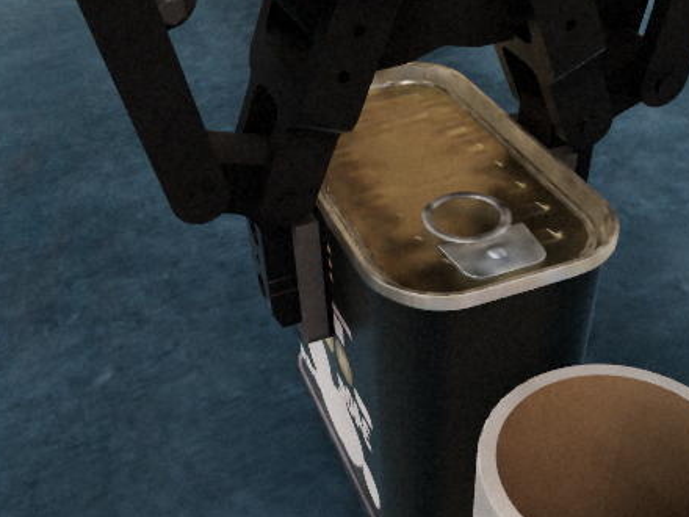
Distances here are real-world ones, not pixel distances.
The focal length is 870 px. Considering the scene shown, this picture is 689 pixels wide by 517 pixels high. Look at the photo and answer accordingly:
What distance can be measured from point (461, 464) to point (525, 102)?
0.085 m

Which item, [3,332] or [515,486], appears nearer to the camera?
[515,486]

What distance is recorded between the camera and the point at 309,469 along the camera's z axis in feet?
0.891

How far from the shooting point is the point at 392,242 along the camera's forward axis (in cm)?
18.1

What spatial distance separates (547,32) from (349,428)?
0.369 feet

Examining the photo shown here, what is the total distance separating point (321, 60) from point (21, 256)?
0.818 feet

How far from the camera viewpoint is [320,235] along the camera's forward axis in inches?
7.41

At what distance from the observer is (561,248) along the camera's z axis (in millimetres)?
178

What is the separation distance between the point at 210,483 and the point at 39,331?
0.103 meters

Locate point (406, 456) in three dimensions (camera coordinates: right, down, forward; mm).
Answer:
(14, 44, 196)

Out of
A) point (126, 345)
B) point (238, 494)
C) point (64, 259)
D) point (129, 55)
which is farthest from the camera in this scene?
point (64, 259)

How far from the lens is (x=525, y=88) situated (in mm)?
207

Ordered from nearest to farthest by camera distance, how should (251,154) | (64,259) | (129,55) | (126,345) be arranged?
(129,55)
(251,154)
(126,345)
(64,259)

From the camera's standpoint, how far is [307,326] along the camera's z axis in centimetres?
20.3

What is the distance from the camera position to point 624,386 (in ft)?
0.557

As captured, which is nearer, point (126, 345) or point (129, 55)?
point (129, 55)

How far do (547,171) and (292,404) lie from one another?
13.2cm

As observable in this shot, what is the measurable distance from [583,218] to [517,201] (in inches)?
0.56

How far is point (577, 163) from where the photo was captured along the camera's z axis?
0.686 feet

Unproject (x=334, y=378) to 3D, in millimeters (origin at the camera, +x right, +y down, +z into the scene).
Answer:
(-3, 32, 232)

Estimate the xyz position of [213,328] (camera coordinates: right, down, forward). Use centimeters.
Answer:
(-4.9, 2.6, 32.4)

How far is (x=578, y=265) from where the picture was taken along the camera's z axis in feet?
0.550

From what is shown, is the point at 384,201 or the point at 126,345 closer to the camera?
the point at 384,201
